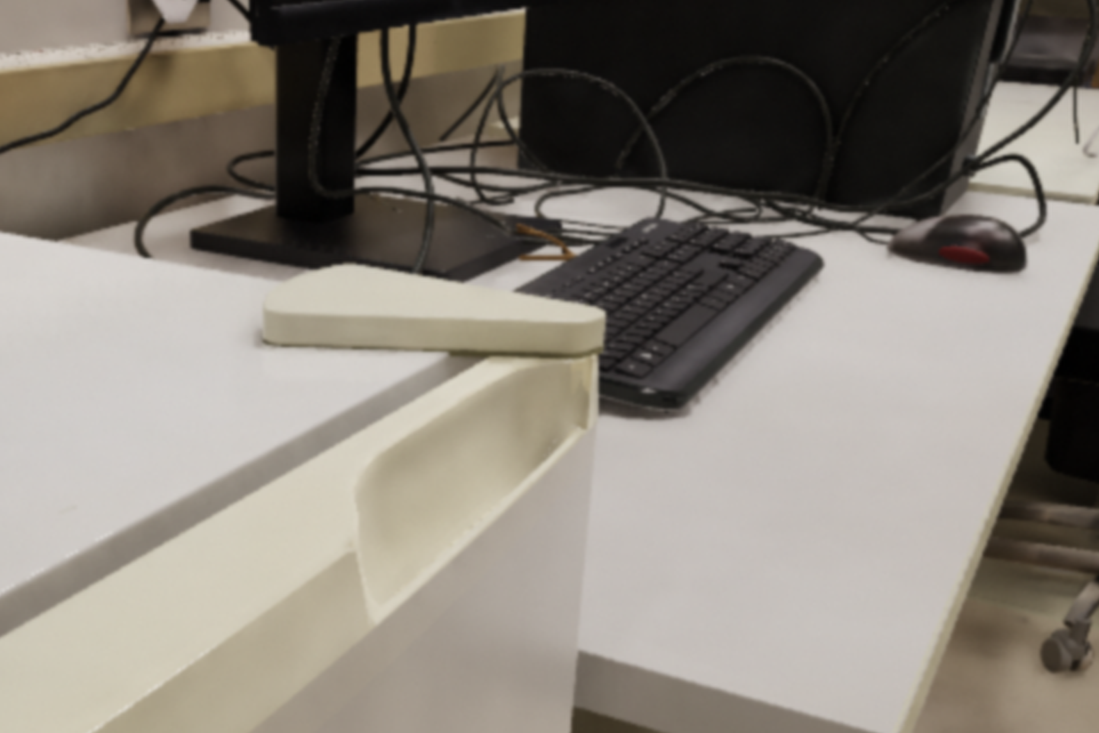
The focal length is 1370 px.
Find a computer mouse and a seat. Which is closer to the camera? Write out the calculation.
Computer mouse: pixel (997, 254), depth ≈ 116.1 cm
Seat: pixel (1029, 553), depth ≈ 197.1 cm
Depths: 116.1 < 197.1
Closer: computer mouse
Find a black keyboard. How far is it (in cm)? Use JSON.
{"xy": [670, 357], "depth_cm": 84.8}
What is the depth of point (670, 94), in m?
1.42
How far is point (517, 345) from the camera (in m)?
0.45
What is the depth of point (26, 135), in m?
1.03
